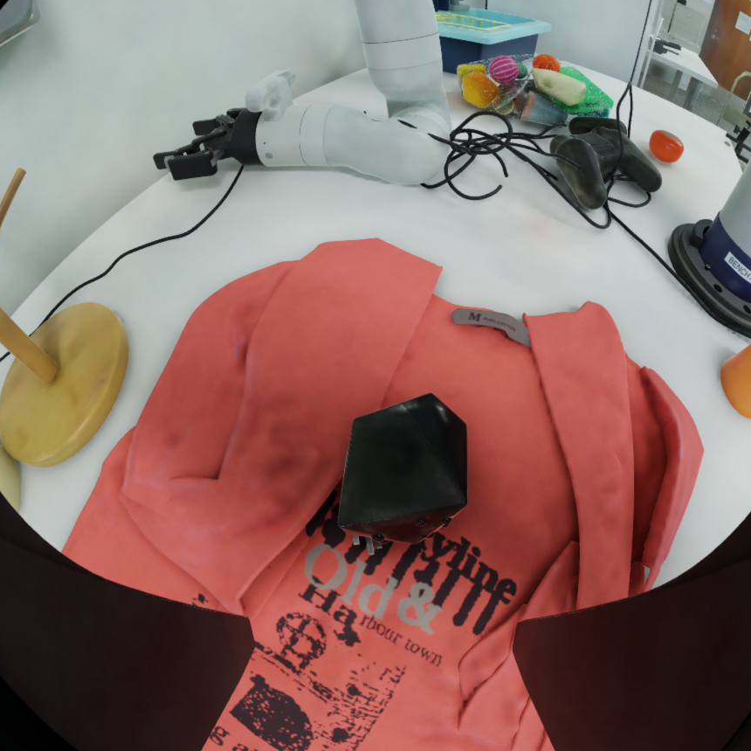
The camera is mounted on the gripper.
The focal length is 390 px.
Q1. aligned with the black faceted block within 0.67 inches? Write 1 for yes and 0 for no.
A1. 0

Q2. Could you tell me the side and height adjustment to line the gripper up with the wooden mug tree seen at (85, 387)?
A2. Roughly 9.4 inches to the left and 1.9 inches up.

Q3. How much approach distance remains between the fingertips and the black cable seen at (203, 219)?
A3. 11.2 inches ahead.

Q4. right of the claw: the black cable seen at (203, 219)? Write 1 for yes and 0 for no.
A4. 0

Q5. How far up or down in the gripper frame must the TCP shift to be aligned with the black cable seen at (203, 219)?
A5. Should be 8.4 inches up.

